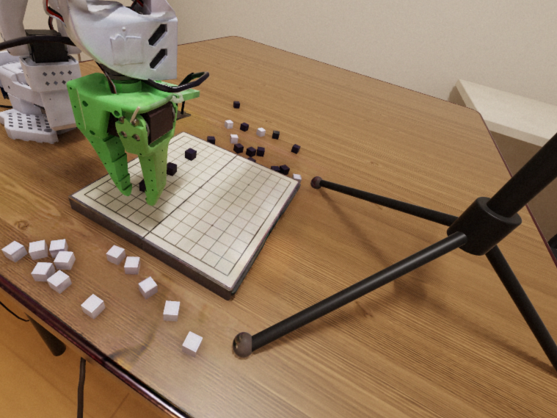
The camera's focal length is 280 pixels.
the depth at the spot at pixel (x=295, y=123)? (Unit: meters) Digits only.
0.541
how far away is the spot at pixel (x=435, y=393) from the camera in this shot
(Unit: meters) Digits only.
0.234
Give me the range from the camera to the spot at pixel (x=405, y=394). (Unit: meters) Digits only.
0.226
Give the 3D distance separating the spot at pixel (x=435, y=393) and the spot at pixel (x=295, y=123). (Unit: meters) Digits only.
0.443
How far away does the spot at pixel (x=210, y=261) sit from the point where this was shot? (Unit: meters) Digits only.
0.238
Determine the distance from the spot at pixel (x=47, y=214) to the spot at pixel (x=434, y=244). (Unit: meters) Digits only.
0.340
How much is the distance from the spot at pixel (x=21, y=192) to the spot at pixel (x=210, y=261)? (Unit: meters) Digits only.
0.215
Camera distance of the spot at pixel (x=21, y=192)? (Unit: meters) Digits only.
0.248
